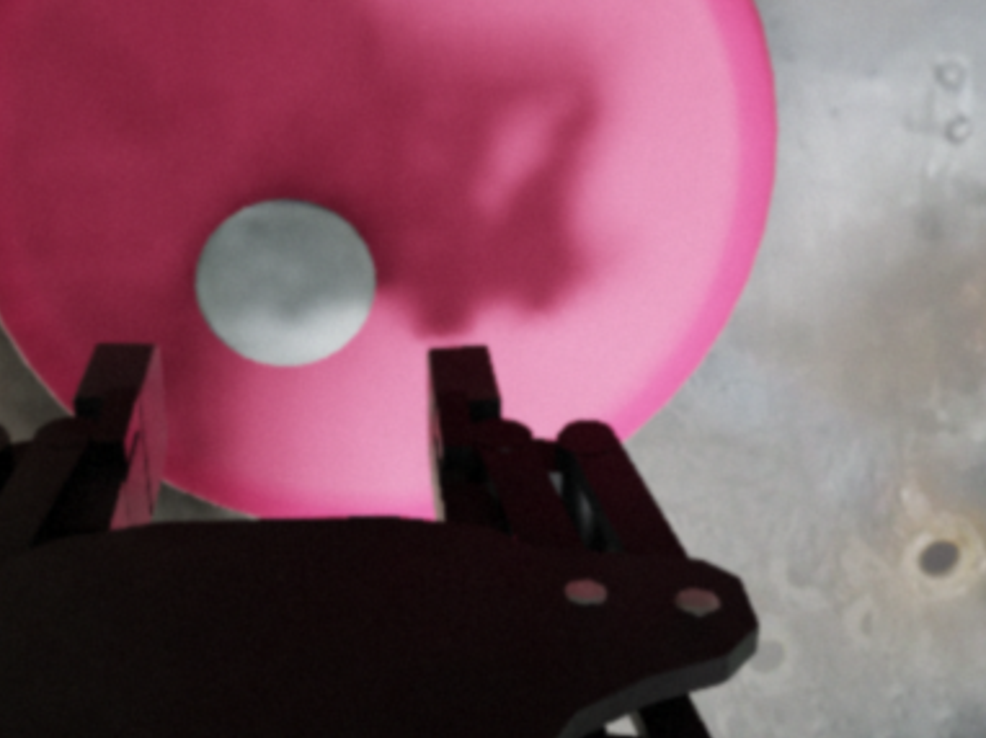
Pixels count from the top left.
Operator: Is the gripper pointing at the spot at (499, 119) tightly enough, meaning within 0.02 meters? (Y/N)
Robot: N
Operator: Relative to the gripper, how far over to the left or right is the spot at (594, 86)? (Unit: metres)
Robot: right by 0.043 meters
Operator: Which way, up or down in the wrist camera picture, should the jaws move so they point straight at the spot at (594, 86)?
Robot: up
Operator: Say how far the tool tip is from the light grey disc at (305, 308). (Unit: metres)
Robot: 0.027 meters
